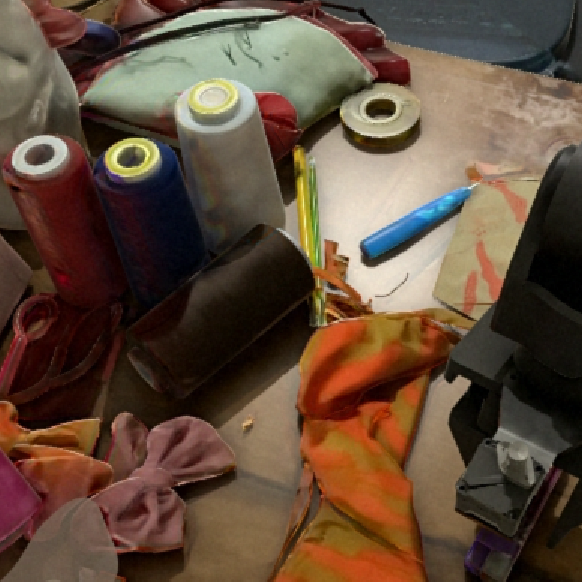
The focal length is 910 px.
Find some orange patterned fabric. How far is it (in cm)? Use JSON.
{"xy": [366, 534], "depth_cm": 47.3}
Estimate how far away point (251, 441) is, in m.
0.510
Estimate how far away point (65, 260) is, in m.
0.525
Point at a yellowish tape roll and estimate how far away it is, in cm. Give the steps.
Position in the image: (369, 98)
Edges: (340, 114), (421, 114)
Size in the image = 421 - 340 = 81 px
Real size ≈ 5.8 cm
Distance from the camera = focal length · real size / size in the image = 910 · 5.8 / 81 = 65.2 cm
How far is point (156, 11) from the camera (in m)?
0.703
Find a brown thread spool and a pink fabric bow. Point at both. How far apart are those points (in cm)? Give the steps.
Brown thread spool: at (260, 258), depth ≈ 52.2 cm
Pink fabric bow: at (198, 450), depth ≈ 49.4 cm
Offset across the image ≈ 10.9 cm
Depth offset = 52.2 - 49.4 = 2.8 cm
Distance = √(offset across the image² + depth offset²) = √(10.9² + 2.8²) = 11.3 cm
